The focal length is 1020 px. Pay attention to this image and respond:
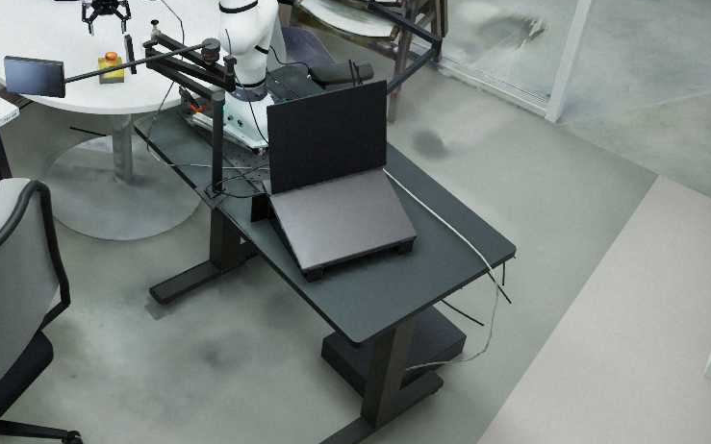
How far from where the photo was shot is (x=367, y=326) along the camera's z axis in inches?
101.37

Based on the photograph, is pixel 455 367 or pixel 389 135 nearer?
pixel 455 367

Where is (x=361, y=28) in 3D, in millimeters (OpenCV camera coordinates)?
(24, -792, 4154)

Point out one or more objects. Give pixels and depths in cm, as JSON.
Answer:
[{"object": "laptop", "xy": [310, 150], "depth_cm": 270.3}]

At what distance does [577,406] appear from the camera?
3419 millimetres

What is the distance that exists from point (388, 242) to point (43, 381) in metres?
1.286

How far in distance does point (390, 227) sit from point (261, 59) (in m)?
0.616

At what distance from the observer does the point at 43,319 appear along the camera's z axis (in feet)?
9.144

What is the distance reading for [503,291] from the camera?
3.761 metres

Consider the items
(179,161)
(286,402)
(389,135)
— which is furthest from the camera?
(389,135)

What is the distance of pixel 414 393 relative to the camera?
3285 millimetres

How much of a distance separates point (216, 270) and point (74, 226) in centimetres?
58.5

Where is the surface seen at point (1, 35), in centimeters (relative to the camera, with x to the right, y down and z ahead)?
(-114.8, -60.7, 330.4)

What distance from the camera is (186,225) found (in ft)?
12.537

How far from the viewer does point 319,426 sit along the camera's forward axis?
3.245 metres

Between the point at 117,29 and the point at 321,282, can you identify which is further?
the point at 117,29

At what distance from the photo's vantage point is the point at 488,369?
11.446ft

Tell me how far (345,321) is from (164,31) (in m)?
1.377
